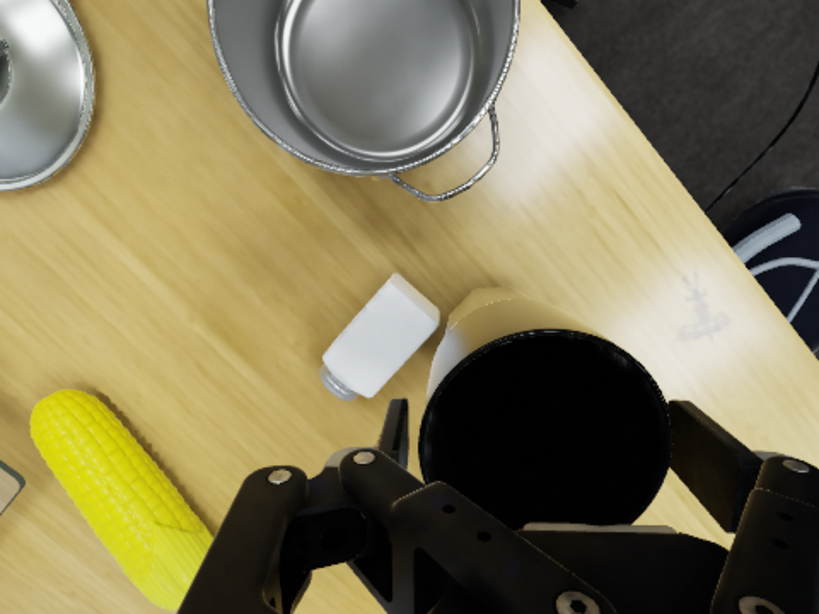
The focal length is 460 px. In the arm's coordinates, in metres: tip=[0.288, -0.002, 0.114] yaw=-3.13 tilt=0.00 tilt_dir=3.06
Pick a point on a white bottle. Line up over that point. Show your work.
White bottle: at (391, 333)
Going straight down, the gripper lands at: (496, 332)
Gap right in the image ≈ -0.056 m
Gap up in the image ≈ 0.008 m
Image right, in the arm's axes = (cos(yaw), sin(yaw)) = (cos(-3.13), sin(-3.13)) = (-1.000, -0.012)
Image up, in the arm's axes = (-sin(yaw), cos(yaw)) = (0.012, -1.000)
Move = gap right × image right + gap up × image up = -0.056 × (-1.000, -0.012) + 0.008 × (0.012, -1.000) = (0.056, -0.007) m
New position = tip + move = (0.288, -0.002) + (0.056, -0.007) = (0.344, -0.009) m
Length of the move = √(0.056² + (-0.007)²) = 0.056 m
Lined up already (within 0.02 m)? 0.056 ≥ 0.02, so no
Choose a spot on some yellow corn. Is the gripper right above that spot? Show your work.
Yellow corn: at (99, 461)
Going straight down, the gripper lands at: (496, 332)
Gap right in the image ≈ -0.217 m
Gap up in the image ≈ -0.066 m
Image right, in the arm's axes = (cos(yaw), sin(yaw)) = (cos(-3.13), sin(-3.13)) = (-1.000, -0.012)
Image up, in the arm's axes = (-sin(yaw), cos(yaw)) = (0.012, -1.000)
Move = gap right × image right + gap up × image up = -0.217 × (-1.000, -0.012) + (-0.066) × (0.012, -1.000) = (0.216, 0.069) m
New position = tip + move = (0.288, -0.002) + (0.216, 0.069) = (0.504, 0.067) m
Length of the move = √(0.216² + 0.069²) = 0.227 m
Lined up (within 0.02 m)? 0.227 ≥ 0.02, so no
